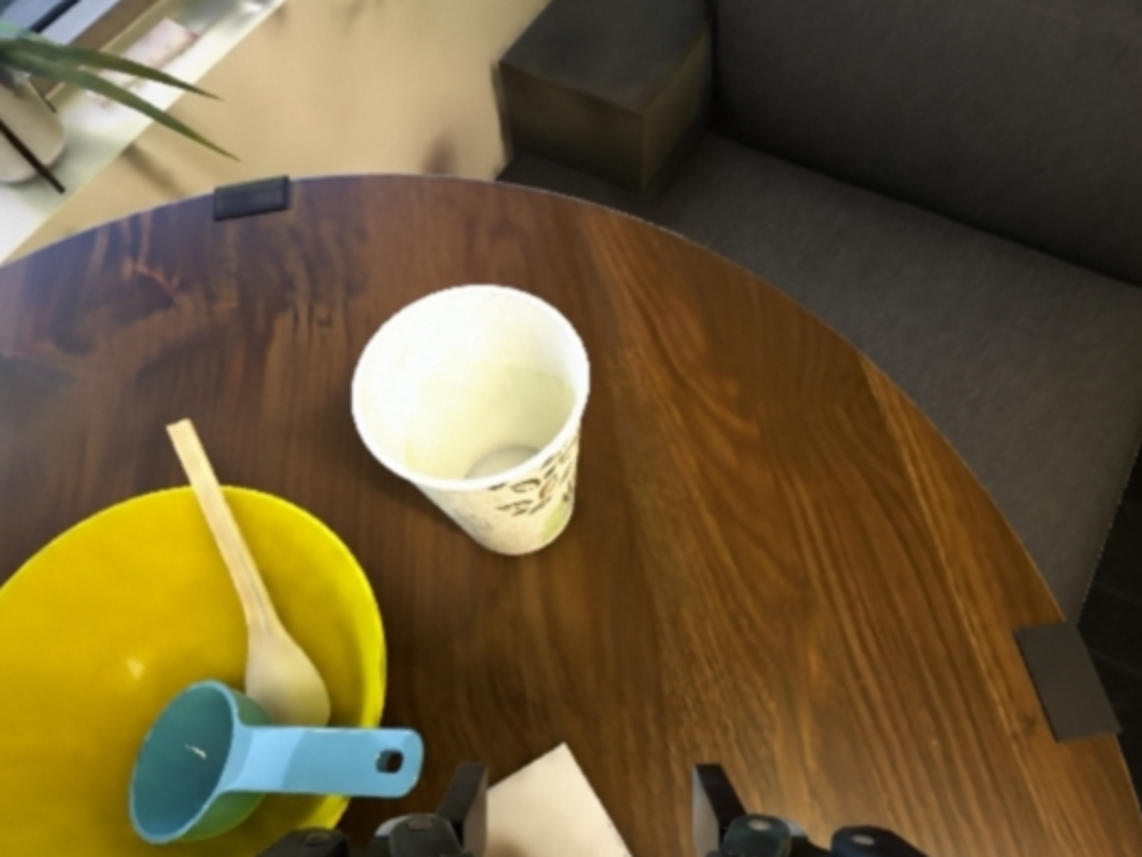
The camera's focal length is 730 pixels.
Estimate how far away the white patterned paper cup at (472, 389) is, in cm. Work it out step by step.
Actual size ≈ 9.6 cm
Opposite edges: (388, 321), (576, 474)
Apparent size = √((576 - 388)² + (474 - 321)²) = 242 px
Distance = focal length × actual size / apparent size = 730 × 9.6 / 242 = 29.0 cm
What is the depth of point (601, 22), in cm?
123.9
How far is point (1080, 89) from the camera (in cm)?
101.9
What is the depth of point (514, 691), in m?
0.336
